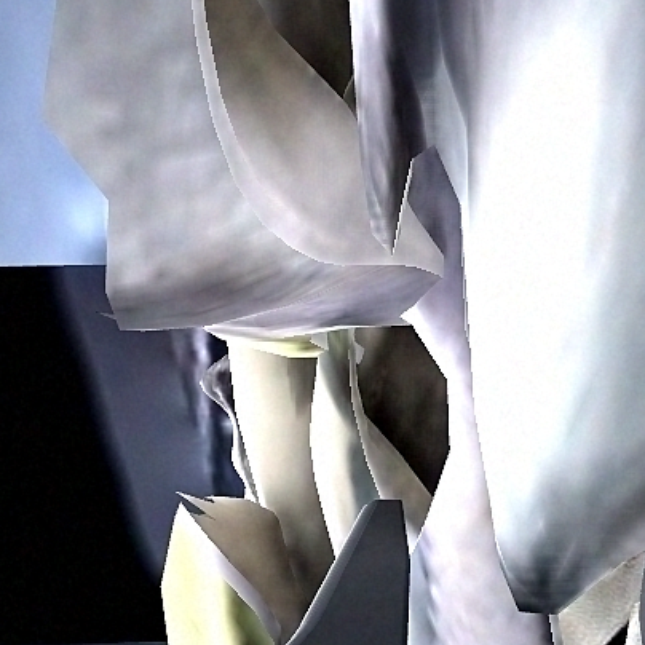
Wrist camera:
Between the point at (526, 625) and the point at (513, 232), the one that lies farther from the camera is the point at (526, 625).
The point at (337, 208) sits 134 millimeters from the camera.
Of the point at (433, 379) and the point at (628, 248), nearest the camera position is the point at (628, 248).
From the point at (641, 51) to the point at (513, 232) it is 15 millimeters.
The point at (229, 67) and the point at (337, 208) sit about 16 millimeters from each other.
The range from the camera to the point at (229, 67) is 132 millimeters.
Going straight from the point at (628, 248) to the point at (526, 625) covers 74 millimeters.
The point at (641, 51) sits 95 millimeters from the camera.
